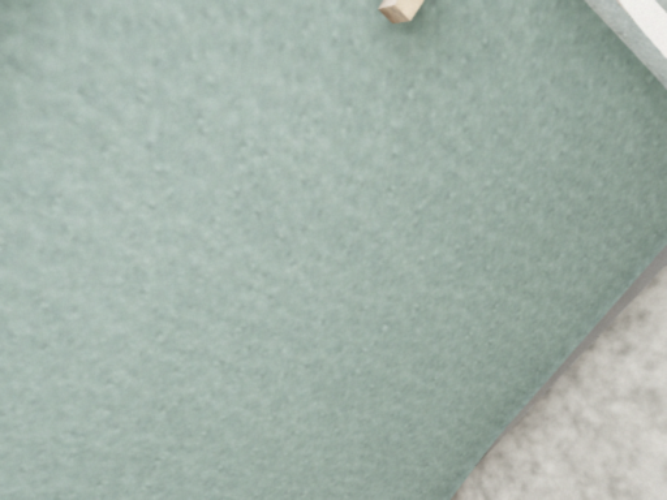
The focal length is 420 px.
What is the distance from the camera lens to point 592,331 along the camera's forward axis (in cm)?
138.3

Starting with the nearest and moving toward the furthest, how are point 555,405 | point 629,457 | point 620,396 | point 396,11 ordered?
point 396,11, point 629,457, point 620,396, point 555,405

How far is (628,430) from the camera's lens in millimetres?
1182

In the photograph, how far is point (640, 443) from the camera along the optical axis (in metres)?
1.147

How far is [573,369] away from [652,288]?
34.8 centimetres

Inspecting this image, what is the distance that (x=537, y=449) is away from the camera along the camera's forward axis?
1350 millimetres

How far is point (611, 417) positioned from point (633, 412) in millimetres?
61

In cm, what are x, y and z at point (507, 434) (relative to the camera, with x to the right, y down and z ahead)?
(60.6, 64.2, 145.1)

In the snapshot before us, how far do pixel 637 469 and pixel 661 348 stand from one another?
34.4 cm

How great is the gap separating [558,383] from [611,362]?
178mm

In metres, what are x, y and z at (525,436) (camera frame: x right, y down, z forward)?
(0.645, 0.627, 1.398)

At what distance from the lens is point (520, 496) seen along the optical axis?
132.5cm

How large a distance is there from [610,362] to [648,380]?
111 millimetres

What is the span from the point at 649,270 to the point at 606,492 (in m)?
0.682

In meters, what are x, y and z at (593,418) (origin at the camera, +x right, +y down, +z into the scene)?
(0.789, 0.512, 1.264)

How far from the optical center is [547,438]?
4.400 feet

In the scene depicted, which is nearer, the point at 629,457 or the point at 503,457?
the point at 629,457

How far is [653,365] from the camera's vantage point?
3.958 feet

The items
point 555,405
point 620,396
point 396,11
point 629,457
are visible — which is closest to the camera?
point 396,11

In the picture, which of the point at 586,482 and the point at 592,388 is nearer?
the point at 586,482

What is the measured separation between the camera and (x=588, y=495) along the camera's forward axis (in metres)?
1.186

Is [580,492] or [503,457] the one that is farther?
[503,457]

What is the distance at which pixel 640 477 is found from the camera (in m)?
1.114
